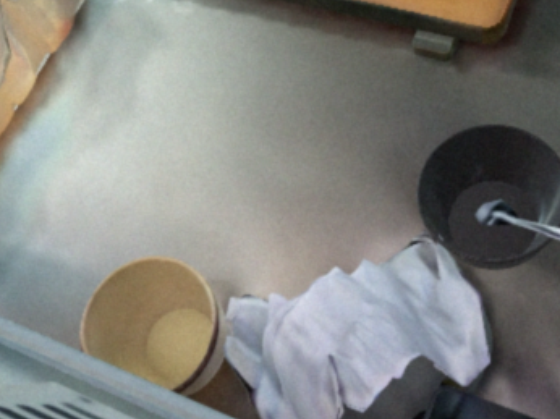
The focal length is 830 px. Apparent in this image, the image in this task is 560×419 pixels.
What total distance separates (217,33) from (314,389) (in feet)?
1.126

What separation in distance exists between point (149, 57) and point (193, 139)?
0.097 metres

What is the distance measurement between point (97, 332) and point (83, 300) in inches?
3.14

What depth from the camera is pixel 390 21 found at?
26.33 inches

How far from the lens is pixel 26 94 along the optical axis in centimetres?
75.0

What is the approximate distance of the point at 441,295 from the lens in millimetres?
579

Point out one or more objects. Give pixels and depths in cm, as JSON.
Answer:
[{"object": "spoon", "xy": [494, 211], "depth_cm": 59.3}, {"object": "dark cup", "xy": [497, 167], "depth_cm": 60.8}]

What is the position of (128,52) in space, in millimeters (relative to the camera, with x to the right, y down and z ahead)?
(-137, -142, 746)

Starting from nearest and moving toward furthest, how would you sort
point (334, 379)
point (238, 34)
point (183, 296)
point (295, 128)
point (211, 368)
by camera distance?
point (334, 379) < point (211, 368) < point (183, 296) < point (295, 128) < point (238, 34)

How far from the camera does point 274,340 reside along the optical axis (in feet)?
1.801

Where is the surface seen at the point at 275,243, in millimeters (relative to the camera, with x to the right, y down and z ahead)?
(-3, 26, 650)

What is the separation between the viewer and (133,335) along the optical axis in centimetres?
63.6

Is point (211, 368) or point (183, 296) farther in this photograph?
point (183, 296)

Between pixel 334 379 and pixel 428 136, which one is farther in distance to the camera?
pixel 428 136

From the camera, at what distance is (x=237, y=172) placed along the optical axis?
67.9 cm

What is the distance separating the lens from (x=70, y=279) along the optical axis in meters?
0.684

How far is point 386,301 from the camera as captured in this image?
557mm

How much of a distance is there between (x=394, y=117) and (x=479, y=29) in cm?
9.3
